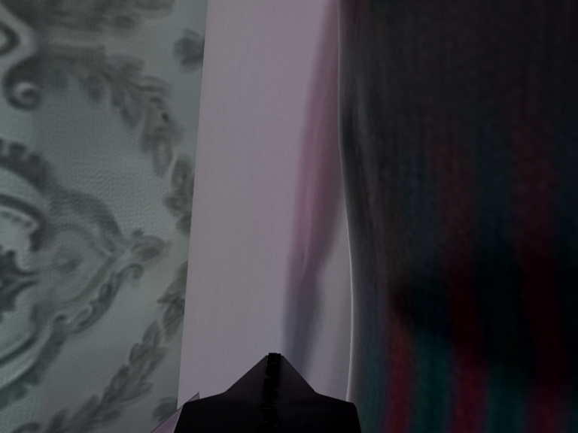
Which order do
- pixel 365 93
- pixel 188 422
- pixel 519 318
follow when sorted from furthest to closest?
pixel 365 93 → pixel 519 318 → pixel 188 422

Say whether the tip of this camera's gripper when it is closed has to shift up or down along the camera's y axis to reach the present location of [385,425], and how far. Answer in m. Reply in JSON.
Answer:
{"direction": "down", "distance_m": 0.020}

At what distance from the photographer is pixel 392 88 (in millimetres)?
113

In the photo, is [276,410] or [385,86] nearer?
[276,410]

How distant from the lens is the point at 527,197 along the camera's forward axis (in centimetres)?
9.5

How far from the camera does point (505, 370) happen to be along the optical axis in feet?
0.34

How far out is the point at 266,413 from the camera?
0.256 feet

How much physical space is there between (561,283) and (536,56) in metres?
0.04

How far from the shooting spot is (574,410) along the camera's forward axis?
0.318 feet

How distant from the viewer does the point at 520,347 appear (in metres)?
0.10

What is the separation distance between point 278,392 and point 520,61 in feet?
0.21

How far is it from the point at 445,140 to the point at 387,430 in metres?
0.07

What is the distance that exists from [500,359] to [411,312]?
0.02m

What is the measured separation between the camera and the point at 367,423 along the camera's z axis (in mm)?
148

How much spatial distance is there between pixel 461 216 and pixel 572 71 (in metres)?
0.03

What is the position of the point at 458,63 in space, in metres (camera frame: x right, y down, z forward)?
(0.030, -0.027, 0.100)

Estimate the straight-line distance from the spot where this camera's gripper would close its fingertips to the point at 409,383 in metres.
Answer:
0.03

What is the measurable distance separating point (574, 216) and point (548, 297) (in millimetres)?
15

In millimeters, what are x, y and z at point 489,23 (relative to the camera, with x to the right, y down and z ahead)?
(33, -32, 95)

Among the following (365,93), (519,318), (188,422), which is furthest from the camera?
(365,93)

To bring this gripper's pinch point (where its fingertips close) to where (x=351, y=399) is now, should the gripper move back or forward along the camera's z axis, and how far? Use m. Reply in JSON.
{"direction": "forward", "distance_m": 0.047}

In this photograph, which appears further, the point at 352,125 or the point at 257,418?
the point at 352,125

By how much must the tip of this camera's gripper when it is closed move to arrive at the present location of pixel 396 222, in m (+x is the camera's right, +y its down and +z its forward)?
(0.026, -0.029, 0.002)

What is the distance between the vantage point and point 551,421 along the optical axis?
10.0cm

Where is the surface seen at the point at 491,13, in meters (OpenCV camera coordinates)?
(0.034, -0.034, 0.095)

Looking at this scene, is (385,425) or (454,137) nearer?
(454,137)

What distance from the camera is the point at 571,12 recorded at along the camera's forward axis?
0.283 feet
